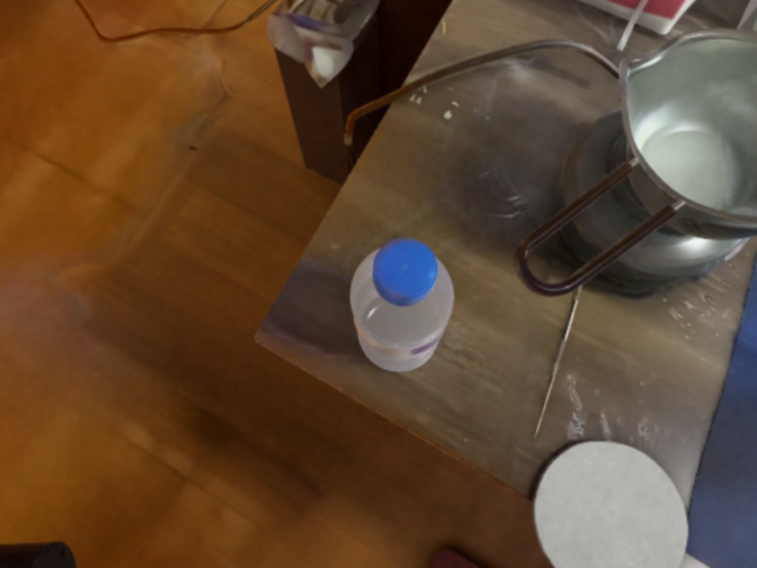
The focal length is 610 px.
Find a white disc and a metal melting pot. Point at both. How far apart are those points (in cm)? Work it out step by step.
White disc: pixel (613, 538), depth ≈ 40.9 cm
Metal melting pot: pixel (690, 131), depth ≈ 41.3 cm
Offset in the image plane ≈ 28.0 cm
Depth offset = 41.3 − 40.9 = 0.4 cm
Total distance = √(offset in the image plane² + depth offset²) = √(28.0² + 0.4²) = 28.0 cm
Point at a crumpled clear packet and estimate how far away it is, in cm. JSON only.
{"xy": [324, 32], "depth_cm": 82.8}
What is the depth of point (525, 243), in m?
0.321
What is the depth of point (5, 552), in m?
0.246
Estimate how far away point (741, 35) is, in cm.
36.9
